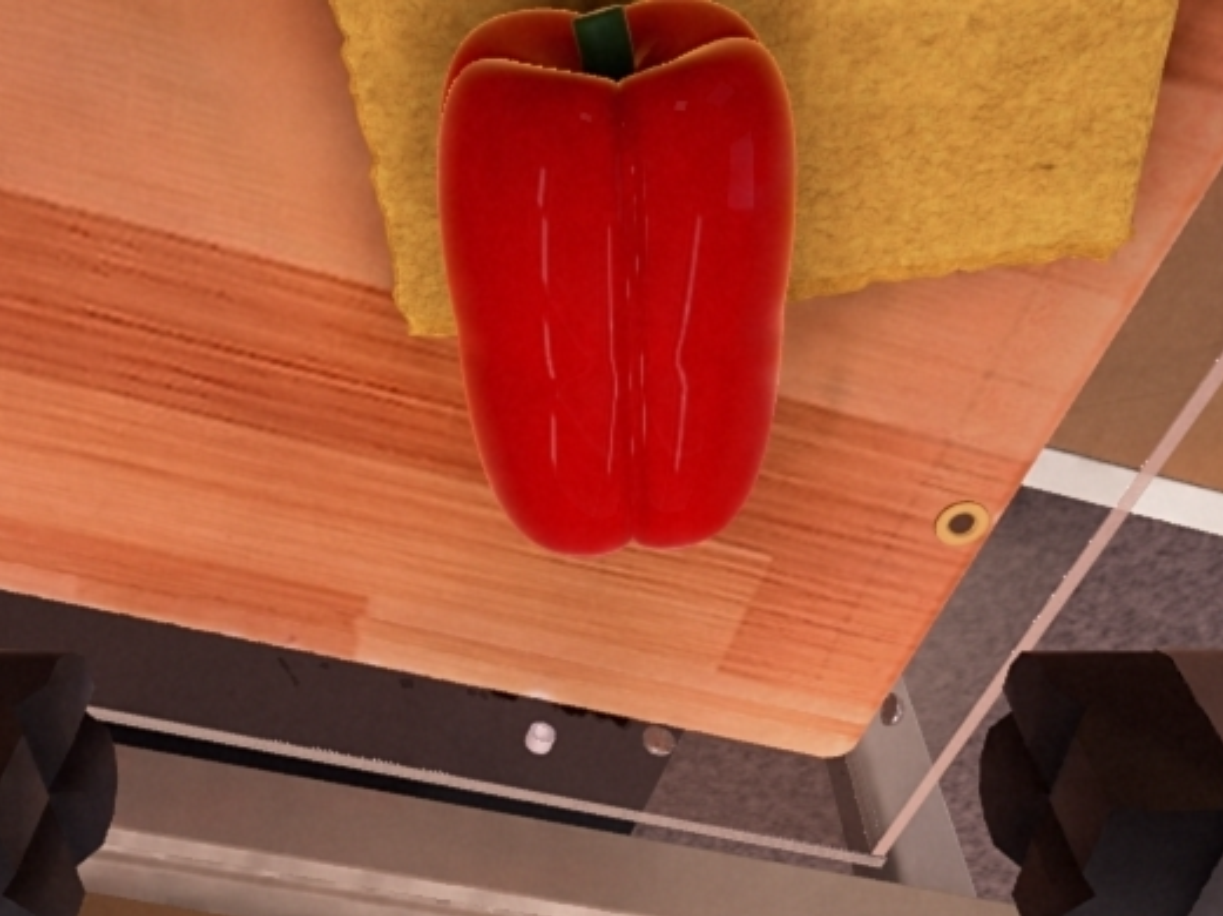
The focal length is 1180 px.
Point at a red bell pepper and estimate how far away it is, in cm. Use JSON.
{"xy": [684, 118], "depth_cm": 12.6}
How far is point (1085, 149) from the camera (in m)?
0.16
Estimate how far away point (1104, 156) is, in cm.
16.3
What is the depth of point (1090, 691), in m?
0.08
